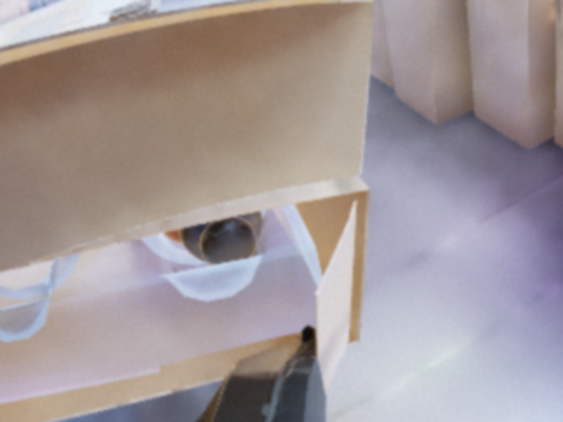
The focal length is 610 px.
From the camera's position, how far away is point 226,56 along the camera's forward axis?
7.8cm

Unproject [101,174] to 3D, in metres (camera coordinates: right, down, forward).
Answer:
(-0.025, -0.005, 0.082)

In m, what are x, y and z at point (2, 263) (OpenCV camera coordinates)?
(-0.042, 0.007, 0.085)

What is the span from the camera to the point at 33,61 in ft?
0.225

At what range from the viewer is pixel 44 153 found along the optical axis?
77 mm

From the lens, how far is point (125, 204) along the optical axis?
0.087 meters

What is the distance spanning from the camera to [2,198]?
78mm

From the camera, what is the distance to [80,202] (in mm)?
84

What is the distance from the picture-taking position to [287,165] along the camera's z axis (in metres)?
0.093

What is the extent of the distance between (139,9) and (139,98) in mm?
396

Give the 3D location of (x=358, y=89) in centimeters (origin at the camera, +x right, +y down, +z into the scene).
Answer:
(1.1, -1.8, 8.7)

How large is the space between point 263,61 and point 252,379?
0.041m

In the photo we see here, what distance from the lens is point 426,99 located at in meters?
0.244

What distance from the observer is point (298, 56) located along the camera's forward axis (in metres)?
0.081
